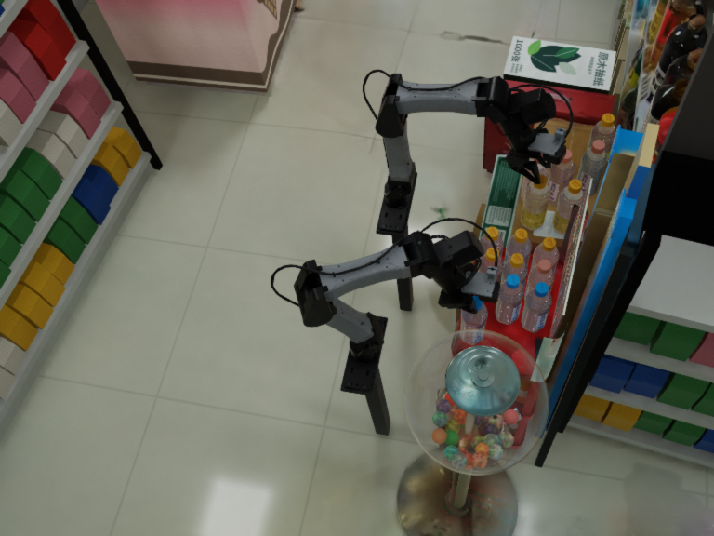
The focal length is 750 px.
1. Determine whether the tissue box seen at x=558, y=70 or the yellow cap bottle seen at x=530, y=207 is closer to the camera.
It's the yellow cap bottle.
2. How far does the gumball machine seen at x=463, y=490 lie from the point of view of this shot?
Roughly 2.12 m.
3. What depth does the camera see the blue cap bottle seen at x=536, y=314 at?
Its depth is about 1.80 m.
